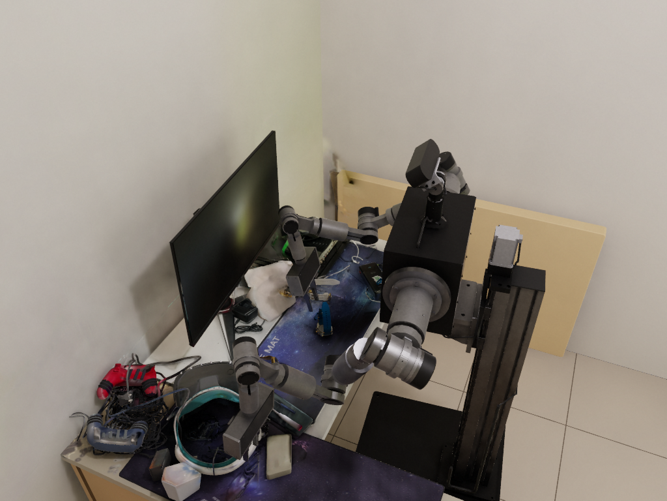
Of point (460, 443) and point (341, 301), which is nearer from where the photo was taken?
point (460, 443)

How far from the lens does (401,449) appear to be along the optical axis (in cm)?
205.3

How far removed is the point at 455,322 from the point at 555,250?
1.215m

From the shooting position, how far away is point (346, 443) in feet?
8.034

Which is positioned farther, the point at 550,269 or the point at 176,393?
the point at 550,269

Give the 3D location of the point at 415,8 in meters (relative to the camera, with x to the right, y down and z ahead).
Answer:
(0.311, -0.920, 2.206)

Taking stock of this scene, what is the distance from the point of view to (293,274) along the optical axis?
1.794 m

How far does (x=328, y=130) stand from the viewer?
105.56 inches

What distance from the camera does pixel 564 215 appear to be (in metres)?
2.445

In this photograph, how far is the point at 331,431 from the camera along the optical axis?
2.494m

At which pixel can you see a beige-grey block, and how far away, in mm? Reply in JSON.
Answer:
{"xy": [277, 443], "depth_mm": 1568}

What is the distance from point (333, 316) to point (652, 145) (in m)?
1.337

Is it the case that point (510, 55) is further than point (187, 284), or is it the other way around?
point (510, 55)

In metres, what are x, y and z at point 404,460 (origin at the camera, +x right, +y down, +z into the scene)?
(0.246, 0.729, 2.019)

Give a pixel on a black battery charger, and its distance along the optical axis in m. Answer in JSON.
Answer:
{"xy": [249, 314], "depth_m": 1.947}

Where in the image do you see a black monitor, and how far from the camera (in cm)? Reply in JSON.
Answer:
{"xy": [248, 226], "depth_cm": 184.1}

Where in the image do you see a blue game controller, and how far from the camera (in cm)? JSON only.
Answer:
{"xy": [109, 442], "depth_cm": 151.5}

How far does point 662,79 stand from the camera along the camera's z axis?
200.2 cm

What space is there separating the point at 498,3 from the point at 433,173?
1.125 m

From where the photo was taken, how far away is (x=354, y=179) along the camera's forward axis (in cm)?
272.1

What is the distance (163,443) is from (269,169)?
0.895 metres
